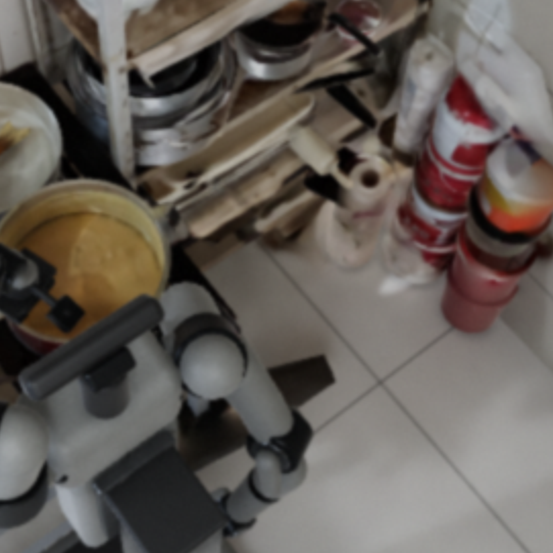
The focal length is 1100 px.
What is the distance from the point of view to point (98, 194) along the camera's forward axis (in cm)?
195.1

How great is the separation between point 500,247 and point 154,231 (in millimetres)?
932

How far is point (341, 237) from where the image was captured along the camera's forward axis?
2.895 metres

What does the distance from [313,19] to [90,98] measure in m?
0.506

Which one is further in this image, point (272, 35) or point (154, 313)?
point (272, 35)

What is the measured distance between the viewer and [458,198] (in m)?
2.616

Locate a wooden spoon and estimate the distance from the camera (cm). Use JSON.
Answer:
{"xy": [3, 139], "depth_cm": 206.7}

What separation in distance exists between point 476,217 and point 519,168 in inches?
6.14

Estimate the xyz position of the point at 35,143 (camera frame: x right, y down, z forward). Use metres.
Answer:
(-0.461, -0.253, 2.083)

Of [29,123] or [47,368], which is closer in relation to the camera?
[47,368]

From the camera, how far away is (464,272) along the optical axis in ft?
8.913

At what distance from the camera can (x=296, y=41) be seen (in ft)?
7.391

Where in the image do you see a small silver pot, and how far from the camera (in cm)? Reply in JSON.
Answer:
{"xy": [292, 66], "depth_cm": 227.0}

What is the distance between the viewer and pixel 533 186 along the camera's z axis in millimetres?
2367

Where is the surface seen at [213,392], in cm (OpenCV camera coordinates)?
(-7.9, 14.2, 138.8)

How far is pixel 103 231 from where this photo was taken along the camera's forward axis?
1.981m

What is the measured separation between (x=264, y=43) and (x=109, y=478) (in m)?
1.038

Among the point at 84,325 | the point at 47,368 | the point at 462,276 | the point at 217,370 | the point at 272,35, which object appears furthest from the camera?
the point at 462,276

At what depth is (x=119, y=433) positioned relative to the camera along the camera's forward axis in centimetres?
138.0
